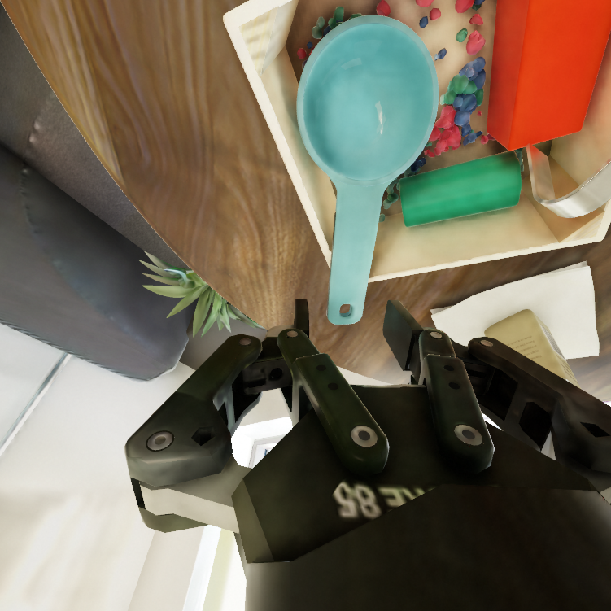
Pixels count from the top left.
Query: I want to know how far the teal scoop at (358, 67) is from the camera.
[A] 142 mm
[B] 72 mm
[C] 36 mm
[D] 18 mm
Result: [A] 142 mm
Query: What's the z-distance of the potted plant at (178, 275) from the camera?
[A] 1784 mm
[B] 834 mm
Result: [B] 834 mm
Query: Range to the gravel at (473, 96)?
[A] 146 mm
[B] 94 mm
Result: [A] 146 mm
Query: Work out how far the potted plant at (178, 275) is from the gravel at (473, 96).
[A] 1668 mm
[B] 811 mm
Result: [B] 811 mm
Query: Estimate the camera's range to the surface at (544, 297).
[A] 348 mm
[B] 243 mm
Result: [B] 243 mm
